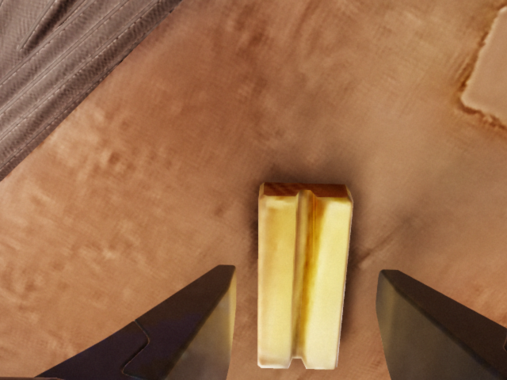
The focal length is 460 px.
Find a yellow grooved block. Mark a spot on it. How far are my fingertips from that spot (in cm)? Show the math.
Where the fingertips would meet: at (306, 289), depth ≈ 10.7 cm
Yellow grooved block: at (308, 225), depth ≈ 10.6 cm
Ahead = object depth - fingertip depth = 10.6 - 10.7 = -0.1 cm
Right of the fingertips ≈ 0.0 cm
Down from the fingertips ≈ -1.5 cm
Total distance = √(ahead² + right² + down²) = √((-0.1)² + 0.0² + (-1.5)²) = 1.5 cm
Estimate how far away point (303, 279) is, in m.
0.112
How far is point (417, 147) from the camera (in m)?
0.103
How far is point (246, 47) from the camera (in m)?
0.095
